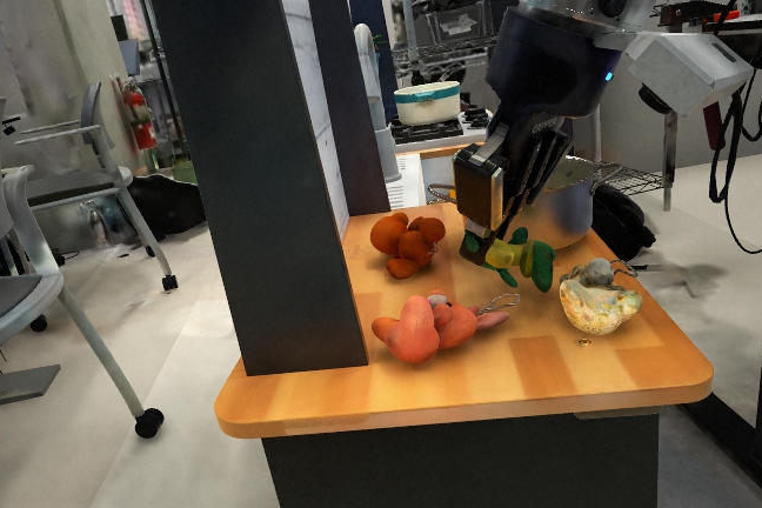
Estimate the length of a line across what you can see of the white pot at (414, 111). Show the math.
True size ≈ 11.5 cm
Edges: (397, 109), (459, 98)
Size in the image = √((459 - 397)² + (109 - 98)²) = 63 px
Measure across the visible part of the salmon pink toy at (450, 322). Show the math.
True size ≈ 3.9 cm
Edges: (434, 289), (461, 343)
Size in the image = √((461 - 434)² + (343 - 289)²) = 60 px
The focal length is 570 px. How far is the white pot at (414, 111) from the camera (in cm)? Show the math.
Depth = focal length × true size / size in the image = 570 × 11.5 / 63 = 104.0 cm
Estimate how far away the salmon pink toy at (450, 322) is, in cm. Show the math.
Depth = focal length × true size / size in the image = 570 × 3.9 / 60 = 37.0 cm
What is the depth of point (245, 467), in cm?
117.0
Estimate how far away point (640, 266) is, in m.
1.73
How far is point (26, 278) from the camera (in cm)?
114.5
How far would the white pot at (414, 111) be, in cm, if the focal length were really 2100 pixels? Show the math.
Depth = focal length × true size / size in the image = 2100 × 11.5 / 63 = 383.3 cm
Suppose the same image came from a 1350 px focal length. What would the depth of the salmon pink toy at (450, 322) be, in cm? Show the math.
Depth = focal length × true size / size in the image = 1350 × 3.9 / 60 = 87.8 cm
